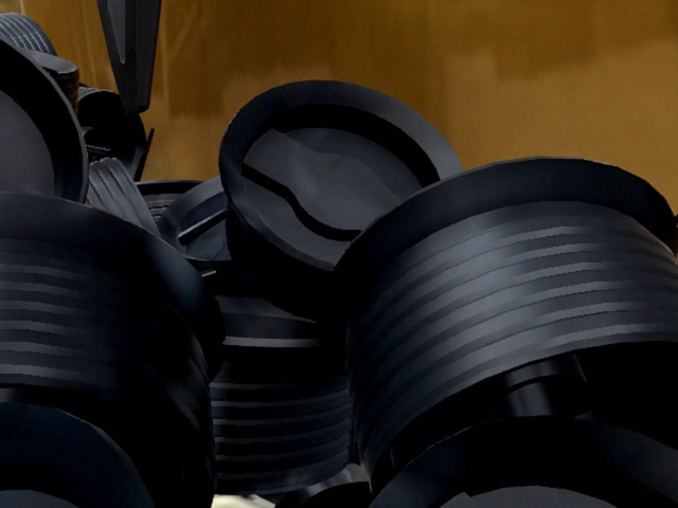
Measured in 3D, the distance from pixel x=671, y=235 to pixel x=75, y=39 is 448mm.
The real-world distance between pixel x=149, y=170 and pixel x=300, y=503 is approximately 303mm.
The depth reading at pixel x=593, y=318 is 86mm.
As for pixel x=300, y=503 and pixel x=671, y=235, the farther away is pixel x=300, y=503.
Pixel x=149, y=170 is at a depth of 443mm.
